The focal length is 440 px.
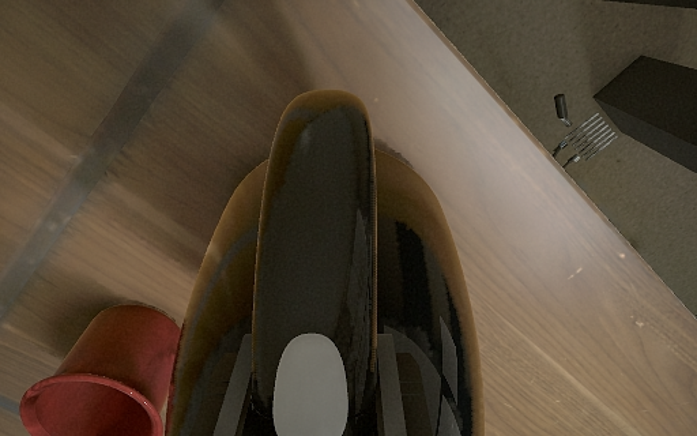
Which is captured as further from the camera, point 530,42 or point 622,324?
point 530,42

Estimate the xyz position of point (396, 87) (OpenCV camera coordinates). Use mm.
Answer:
(30, -81, 273)

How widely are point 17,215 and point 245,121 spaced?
182 millimetres

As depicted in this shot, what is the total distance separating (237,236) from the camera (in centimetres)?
21.0

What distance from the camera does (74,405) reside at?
332 mm

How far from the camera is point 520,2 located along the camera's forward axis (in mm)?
1039

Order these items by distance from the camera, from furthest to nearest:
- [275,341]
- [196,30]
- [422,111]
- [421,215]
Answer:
[422,111] → [196,30] → [421,215] → [275,341]

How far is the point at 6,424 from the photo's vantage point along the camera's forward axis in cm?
41.8

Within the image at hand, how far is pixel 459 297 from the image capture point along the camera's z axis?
0.660ft

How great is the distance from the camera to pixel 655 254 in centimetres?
139.0

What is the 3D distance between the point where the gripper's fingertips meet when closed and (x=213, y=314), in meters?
0.062

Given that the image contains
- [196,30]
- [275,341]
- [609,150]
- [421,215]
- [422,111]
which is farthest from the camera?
[609,150]

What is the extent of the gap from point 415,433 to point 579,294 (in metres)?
0.300

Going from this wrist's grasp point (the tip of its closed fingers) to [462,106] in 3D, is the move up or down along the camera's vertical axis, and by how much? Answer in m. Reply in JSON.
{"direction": "up", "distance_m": 0.117}

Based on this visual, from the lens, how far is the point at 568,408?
0.420 meters

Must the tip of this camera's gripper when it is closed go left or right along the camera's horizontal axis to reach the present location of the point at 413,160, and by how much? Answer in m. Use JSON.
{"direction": "right", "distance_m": 0.052}

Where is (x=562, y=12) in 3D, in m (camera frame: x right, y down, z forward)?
(0.512, -0.490, 1.052)

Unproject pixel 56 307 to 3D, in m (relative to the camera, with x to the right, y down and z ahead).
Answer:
(-0.233, 0.071, 0.352)

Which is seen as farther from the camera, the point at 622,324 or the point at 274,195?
the point at 622,324

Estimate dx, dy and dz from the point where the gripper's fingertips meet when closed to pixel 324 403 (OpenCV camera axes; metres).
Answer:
(0.004, -0.005, -0.035)

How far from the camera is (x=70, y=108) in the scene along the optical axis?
0.907 feet

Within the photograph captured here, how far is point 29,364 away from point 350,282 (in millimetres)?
404

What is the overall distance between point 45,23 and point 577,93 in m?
1.197

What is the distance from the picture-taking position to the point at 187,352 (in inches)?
6.85

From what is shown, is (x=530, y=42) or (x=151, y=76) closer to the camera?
(x=151, y=76)

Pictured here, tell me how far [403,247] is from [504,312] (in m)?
0.207

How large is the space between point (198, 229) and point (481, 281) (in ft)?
0.719
